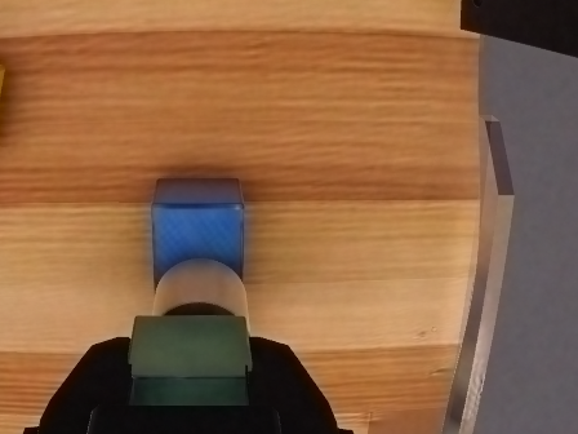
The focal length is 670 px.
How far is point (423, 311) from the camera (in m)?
0.25
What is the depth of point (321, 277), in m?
0.24
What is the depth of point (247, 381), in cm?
14.3
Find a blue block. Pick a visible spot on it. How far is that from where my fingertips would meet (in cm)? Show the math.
Where the fingertips would meet: pixel (190, 372), depth ~ 16.9 cm
Blue block: pixel (187, 225), depth ~ 20.4 cm
Forward = object depth - fingertip depth = 20.4 - 16.9 = 3.5 cm
Right of the fingertips ~ -0.1 cm
Down from the fingertips ~ -3.7 cm
Distance = sqrt(forward**2 + right**2 + down**2) = sqrt(3.5**2 + (-0.1)**2 + (-3.7)**2) = 5.1 cm
